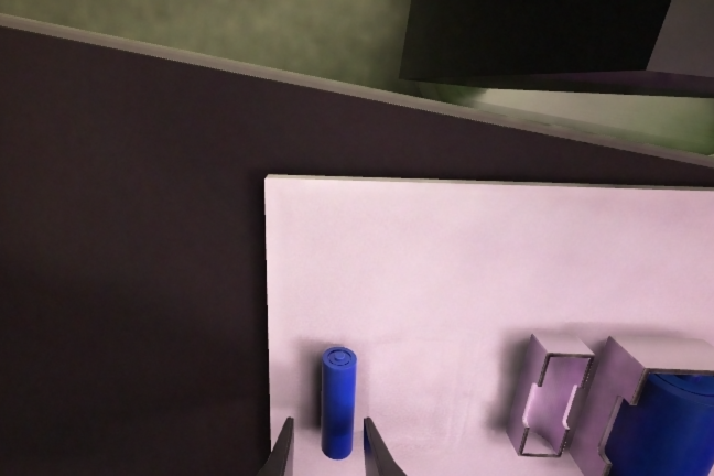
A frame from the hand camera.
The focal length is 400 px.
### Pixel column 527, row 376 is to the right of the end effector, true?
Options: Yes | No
Yes

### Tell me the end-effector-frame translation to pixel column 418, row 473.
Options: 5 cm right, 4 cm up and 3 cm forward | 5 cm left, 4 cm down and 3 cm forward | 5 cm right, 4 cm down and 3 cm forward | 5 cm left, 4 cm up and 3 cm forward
5 cm right, 4 cm down and 3 cm forward

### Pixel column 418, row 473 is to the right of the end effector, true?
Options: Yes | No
Yes

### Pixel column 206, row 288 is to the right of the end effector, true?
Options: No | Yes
No

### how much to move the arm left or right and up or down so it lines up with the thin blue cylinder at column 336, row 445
0 cm right and 1 cm down.

